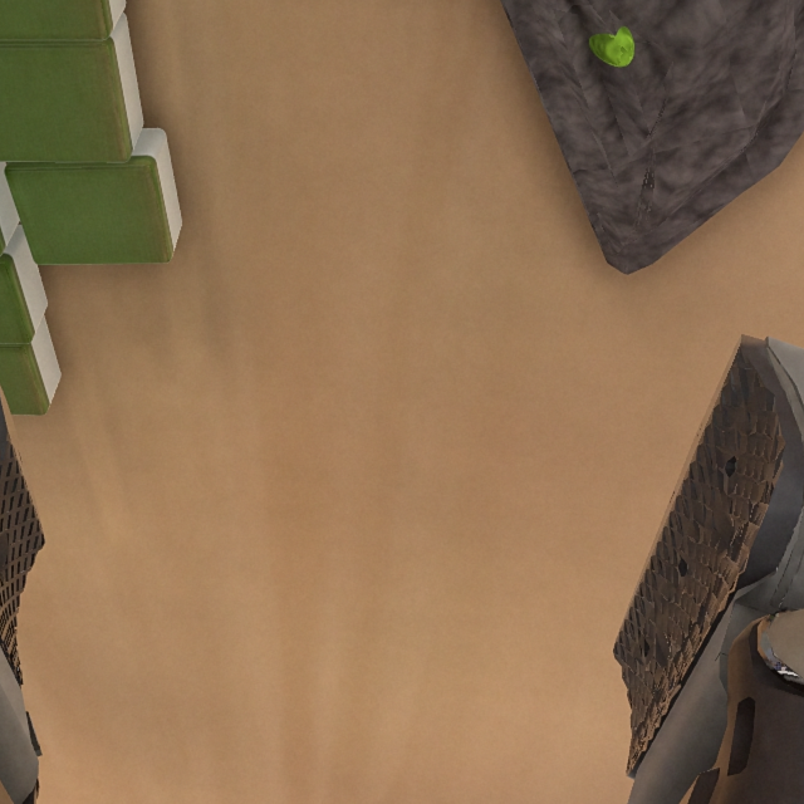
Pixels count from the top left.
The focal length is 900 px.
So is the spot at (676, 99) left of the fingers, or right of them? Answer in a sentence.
Relative to the gripper, the spot at (676, 99) is on the right.
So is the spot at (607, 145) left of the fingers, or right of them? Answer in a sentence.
Relative to the gripper, the spot at (607, 145) is on the right.
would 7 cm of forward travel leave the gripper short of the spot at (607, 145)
yes
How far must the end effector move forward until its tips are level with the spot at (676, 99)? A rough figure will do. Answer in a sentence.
The forward offset of the spot at (676, 99) from the gripper's fingertips along the gripper's pointing direction is 8 cm.
